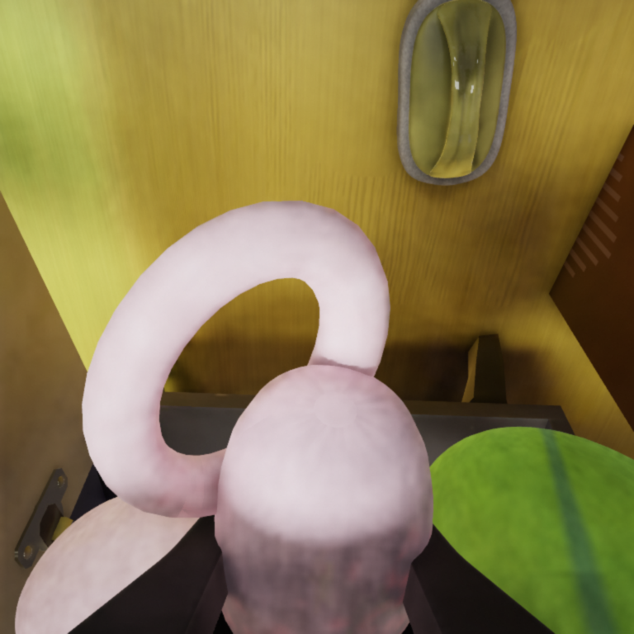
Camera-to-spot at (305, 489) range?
6.1 cm from the camera.

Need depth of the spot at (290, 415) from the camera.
Around 6.3 cm.

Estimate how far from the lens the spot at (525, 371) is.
The camera is 57.5 cm from the spot at (525, 371).

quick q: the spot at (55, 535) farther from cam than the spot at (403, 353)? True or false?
false

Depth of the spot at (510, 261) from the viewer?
The spot at (510, 261) sits about 49.6 cm away.

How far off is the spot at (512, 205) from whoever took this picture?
Close to 46.4 cm.

